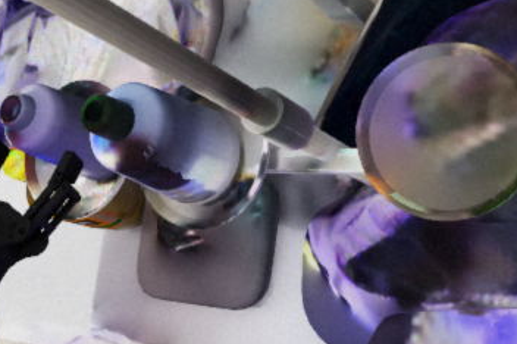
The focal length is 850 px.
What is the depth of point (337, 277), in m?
0.722
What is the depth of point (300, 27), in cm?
101.0
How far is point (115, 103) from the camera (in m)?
0.566
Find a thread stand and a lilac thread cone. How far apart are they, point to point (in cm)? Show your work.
Thread stand: at (483, 128), depth: about 57.0 cm
Lilac thread cone: at (200, 158), depth: about 60.9 cm
Gap in the image plane: about 19.2 cm
Depth gap = 60.9 - 57.0 = 3.9 cm
Distance = sqrt(gap in the image plane^2 + depth gap^2) = sqrt(19.2^2 + 3.9^2) = 19.6 cm
